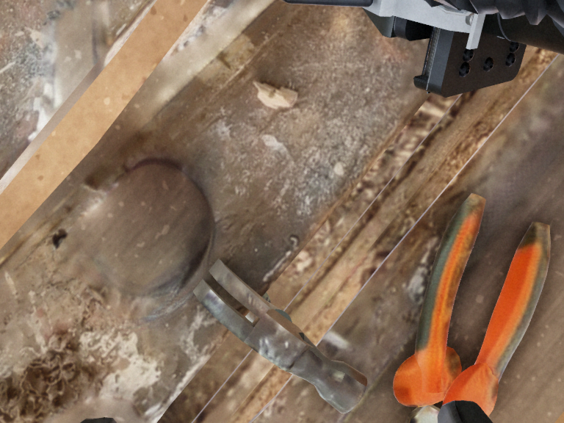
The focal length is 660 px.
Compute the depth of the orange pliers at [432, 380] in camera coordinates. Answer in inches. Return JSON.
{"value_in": 15.2}

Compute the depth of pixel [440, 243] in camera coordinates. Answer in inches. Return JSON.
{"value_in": 15.6}

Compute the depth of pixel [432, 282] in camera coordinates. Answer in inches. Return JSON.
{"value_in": 15.4}

